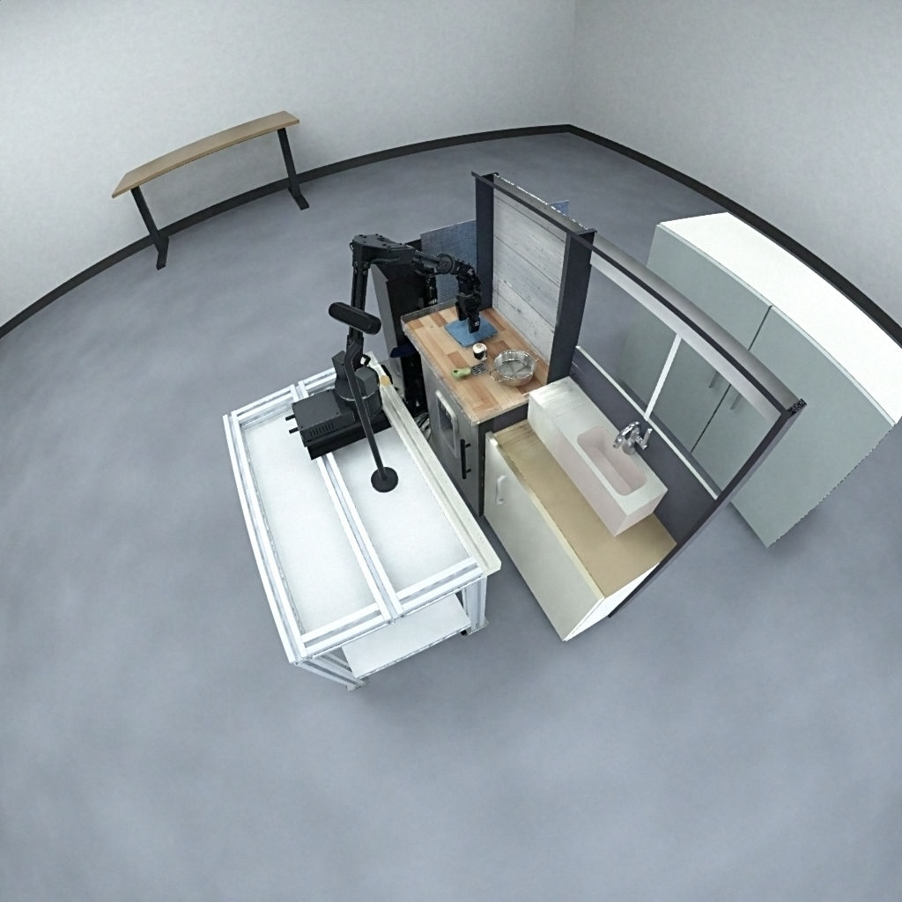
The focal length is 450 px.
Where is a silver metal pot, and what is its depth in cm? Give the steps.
Pixel: (511, 373)
Edge pixels: (495, 359), (533, 372)
Span in the image = √((533 − 495)² + (372 − 359)²) = 40 px
True span ≈ 9.5 cm
Depth = focal length × true span / span in the image = 450 × 9.5 / 40 = 106.9 cm
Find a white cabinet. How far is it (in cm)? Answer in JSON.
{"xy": [557, 585], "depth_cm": 98.0}
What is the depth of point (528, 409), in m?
1.016
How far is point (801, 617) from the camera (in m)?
1.079
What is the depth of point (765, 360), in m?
0.976
